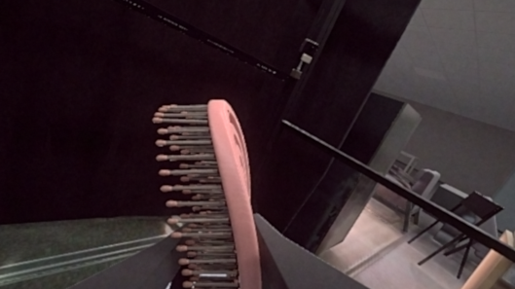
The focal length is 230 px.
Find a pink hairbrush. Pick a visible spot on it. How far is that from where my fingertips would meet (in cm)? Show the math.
Where the fingertips would meet: at (225, 228), depth ~ 11.4 cm
Pink hairbrush: at (244, 255), depth ~ 6.7 cm
Ahead = object depth - fingertip depth = 6.7 - 11.4 = -4.7 cm
Right of the fingertips ~ 0.8 cm
Down from the fingertips ~ -1.1 cm
Total distance = sqrt(ahead**2 + right**2 + down**2) = sqrt((-4.7)**2 + 0.8**2 + (-1.1)**2) = 4.9 cm
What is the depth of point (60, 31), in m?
0.74
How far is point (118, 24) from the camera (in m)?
0.83
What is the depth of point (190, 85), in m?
1.08
